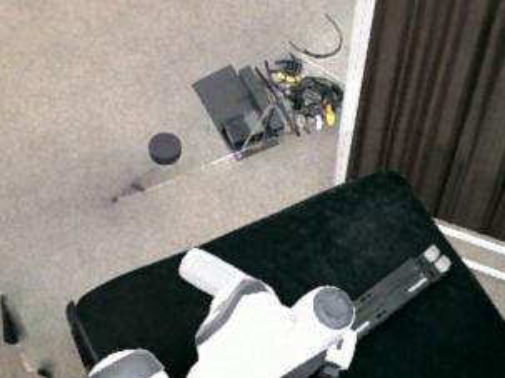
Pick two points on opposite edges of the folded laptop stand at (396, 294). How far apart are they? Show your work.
Physical size ≈ 6.5 cm
Opposite edges: (384, 278), (404, 304)
Apparent size = √((404 - 384)² + (304 - 278)²) = 33 px
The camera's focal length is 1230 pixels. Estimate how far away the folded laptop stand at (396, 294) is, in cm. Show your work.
Distance = focal length × physical size / apparent size = 1230 × 6.5 / 33 = 242.3 cm
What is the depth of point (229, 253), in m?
2.374
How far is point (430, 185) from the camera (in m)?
2.976
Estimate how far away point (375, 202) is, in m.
2.452
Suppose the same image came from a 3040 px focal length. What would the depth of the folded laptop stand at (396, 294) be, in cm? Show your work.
Distance = focal length × physical size / apparent size = 3040 × 6.5 / 33 = 598.8 cm
